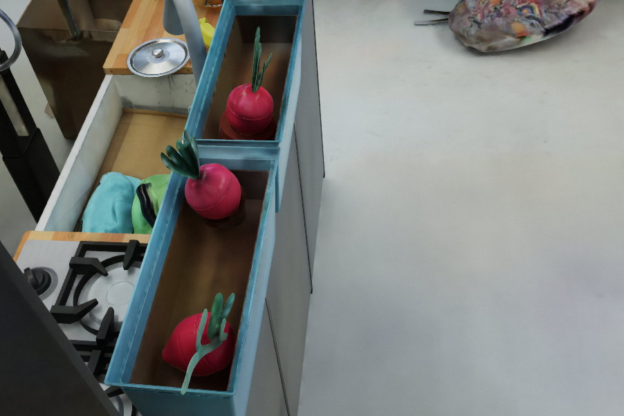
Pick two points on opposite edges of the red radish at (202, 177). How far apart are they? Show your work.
Physical size: about 4.1 cm
Edges: (185, 195), (217, 163)
Apparent size = sqrt((217 - 185)^2 + (195 - 163)^2) = 45 px
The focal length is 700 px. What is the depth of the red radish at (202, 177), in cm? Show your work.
Distance from the camera = focal length * physical size / apparent size = 700 * 4.1 / 45 = 63.8 cm
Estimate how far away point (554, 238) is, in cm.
148.3
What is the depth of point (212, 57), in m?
0.784
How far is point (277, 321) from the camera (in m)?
0.988
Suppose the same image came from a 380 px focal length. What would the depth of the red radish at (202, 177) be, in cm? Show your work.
Distance from the camera = focal length * physical size / apparent size = 380 * 4.1 / 45 = 34.6 cm
